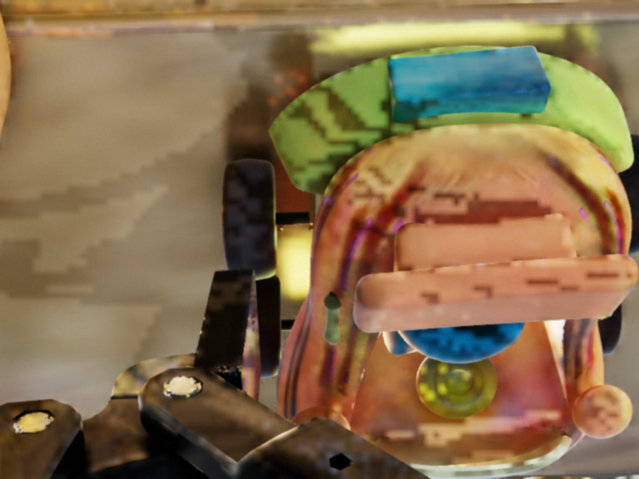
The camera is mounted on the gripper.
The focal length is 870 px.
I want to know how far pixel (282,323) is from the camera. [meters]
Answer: I'd estimate 0.234 meters.
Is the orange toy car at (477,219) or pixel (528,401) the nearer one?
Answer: The orange toy car at (477,219) is closest.
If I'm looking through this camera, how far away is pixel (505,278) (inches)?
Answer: 5.8 inches.
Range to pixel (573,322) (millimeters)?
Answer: 178 millimeters from the camera.
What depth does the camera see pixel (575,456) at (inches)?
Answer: Estimated at 13.4 inches.
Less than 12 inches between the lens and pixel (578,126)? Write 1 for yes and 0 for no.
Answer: 1
